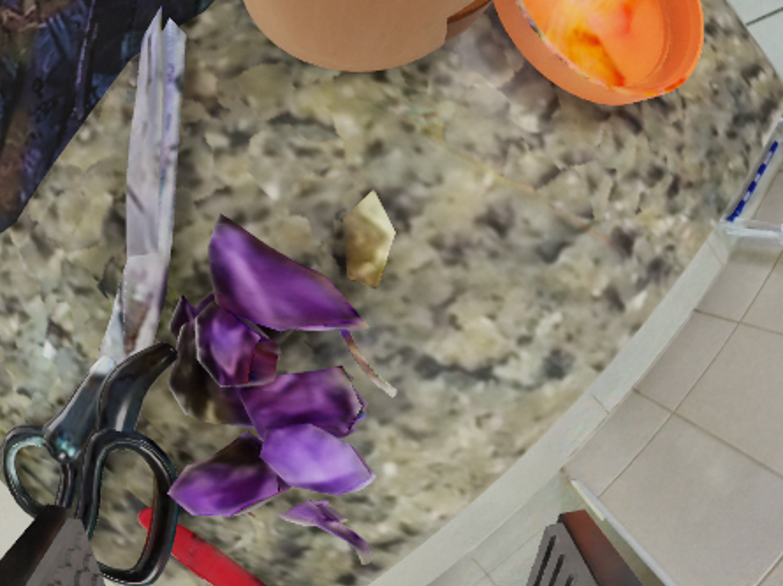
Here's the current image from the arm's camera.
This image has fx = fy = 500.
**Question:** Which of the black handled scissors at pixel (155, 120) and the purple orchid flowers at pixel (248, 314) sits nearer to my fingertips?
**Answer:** purple orchid flowers

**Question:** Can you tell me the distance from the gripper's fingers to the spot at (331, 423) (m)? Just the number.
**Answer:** 0.055

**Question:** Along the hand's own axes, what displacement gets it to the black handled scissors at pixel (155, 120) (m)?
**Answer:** left by 0.049 / up by 0.075 / forward by 0.080

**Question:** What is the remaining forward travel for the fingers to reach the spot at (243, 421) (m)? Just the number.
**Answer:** 0.054

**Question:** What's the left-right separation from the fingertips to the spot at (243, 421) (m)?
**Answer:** left by 0.021

